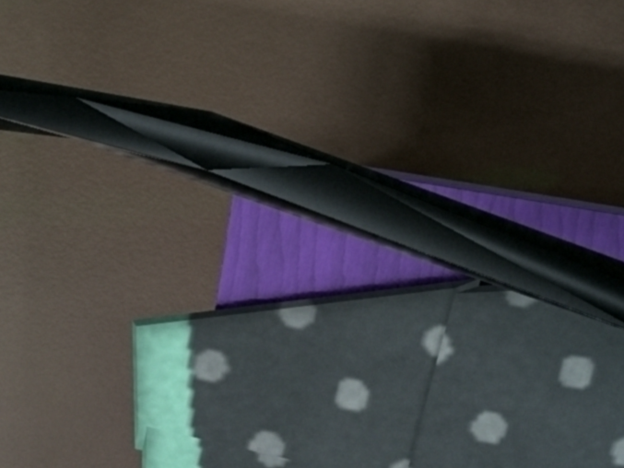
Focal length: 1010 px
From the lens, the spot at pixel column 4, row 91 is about 74 millimetres away.
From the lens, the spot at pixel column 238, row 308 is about 246 millimetres away.
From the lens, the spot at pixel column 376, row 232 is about 78 millimetres away.
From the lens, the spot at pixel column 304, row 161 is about 78 millimetres away.
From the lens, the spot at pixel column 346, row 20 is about 338 millimetres away.
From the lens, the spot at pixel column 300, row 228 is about 246 millimetres away.
